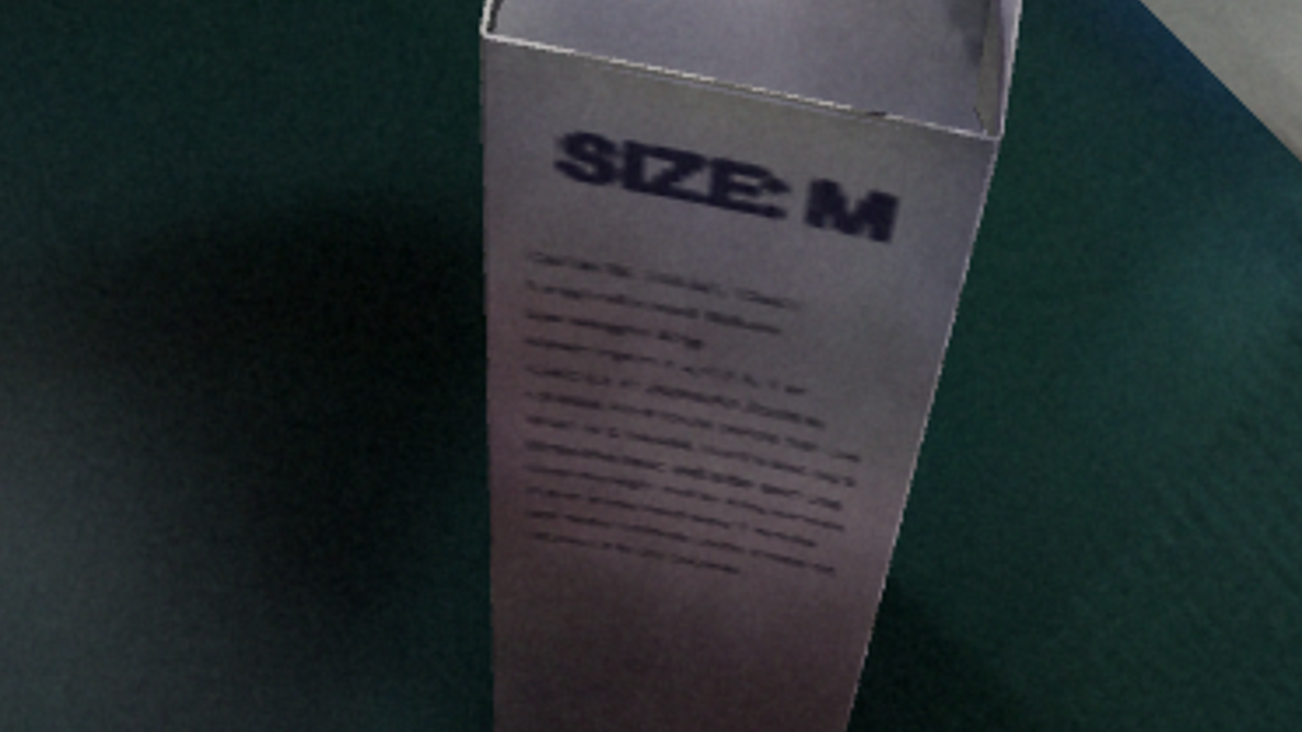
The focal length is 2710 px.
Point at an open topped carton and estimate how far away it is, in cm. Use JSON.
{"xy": [764, 348], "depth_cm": 26.5}
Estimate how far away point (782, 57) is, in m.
0.227
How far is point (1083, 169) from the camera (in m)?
0.444
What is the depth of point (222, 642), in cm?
38.0
